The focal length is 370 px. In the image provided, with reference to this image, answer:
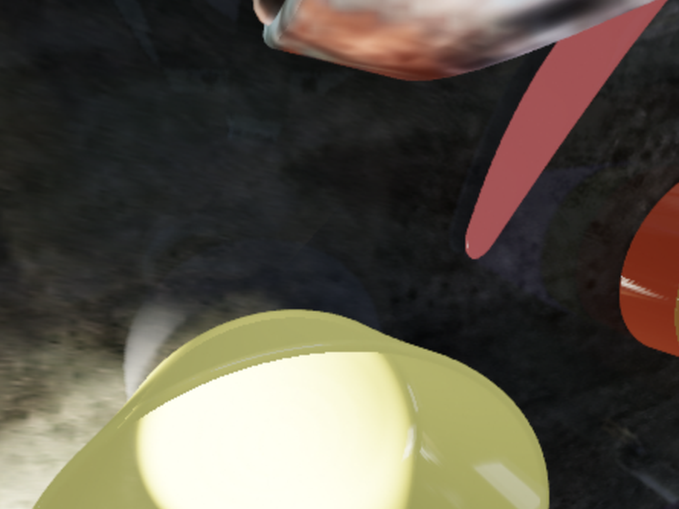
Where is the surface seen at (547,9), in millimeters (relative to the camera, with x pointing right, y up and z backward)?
(12, 15, -26)

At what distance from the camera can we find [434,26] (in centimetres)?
2.9

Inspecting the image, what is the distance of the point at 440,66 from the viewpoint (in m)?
0.038

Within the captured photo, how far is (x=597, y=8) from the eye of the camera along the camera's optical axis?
0.025 meters

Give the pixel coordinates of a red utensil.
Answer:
(574, 60)

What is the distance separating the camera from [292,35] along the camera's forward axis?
0.035m

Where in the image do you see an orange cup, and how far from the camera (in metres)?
(678, 218), 0.143 metres

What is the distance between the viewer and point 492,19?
0.027 meters

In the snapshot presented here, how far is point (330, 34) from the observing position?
0.033 metres

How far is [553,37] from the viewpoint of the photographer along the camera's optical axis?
1.15 inches

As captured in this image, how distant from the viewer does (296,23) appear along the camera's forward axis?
3.2 cm
